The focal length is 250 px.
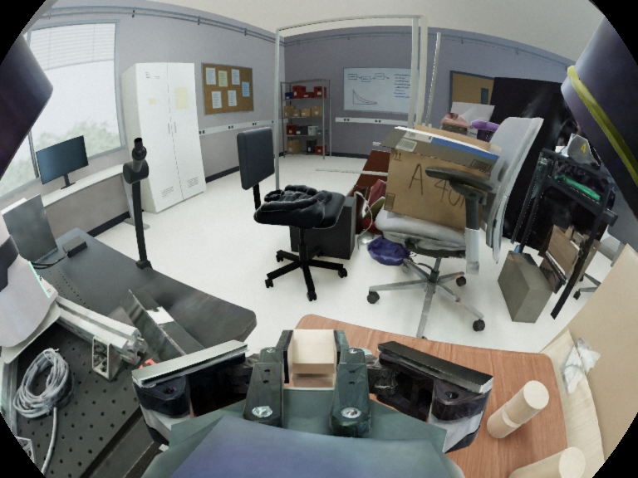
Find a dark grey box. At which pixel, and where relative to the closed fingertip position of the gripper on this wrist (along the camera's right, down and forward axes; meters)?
(517, 280), offset (1.187, 0.174, 0.987)

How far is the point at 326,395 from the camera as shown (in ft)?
0.260

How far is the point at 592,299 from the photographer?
0.560 feet

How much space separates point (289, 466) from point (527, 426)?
0.930ft

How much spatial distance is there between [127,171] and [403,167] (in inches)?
35.10

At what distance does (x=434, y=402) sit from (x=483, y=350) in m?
0.239

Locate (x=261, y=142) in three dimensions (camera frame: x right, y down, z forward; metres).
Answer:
(-0.324, -0.544, 1.310)

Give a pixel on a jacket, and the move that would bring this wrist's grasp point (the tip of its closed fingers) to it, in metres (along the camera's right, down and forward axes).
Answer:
(291, 207), offset (-0.129, -0.224, 1.025)

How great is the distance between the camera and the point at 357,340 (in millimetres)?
268

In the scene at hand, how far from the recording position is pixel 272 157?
147.8 centimetres

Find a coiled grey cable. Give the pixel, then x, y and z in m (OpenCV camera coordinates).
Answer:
[67,369], at (-0.347, 0.181, 0.184)

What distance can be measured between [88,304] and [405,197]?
41.77 inches

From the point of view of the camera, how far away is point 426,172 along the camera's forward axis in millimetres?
790

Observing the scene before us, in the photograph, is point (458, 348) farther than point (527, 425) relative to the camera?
Yes

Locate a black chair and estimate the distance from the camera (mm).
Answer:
(250,158), 1221 mm

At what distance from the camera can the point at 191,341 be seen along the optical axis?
0.300m

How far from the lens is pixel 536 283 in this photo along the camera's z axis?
1015 mm

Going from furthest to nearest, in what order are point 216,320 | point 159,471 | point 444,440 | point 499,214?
point 499,214, point 216,320, point 444,440, point 159,471

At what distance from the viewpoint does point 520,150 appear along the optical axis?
654mm

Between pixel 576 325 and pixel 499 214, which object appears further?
pixel 499 214

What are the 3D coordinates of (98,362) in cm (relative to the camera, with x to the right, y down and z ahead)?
(-31.0, 17.3, 22.3)

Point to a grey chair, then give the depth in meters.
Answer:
(455,246), 0.918 meters
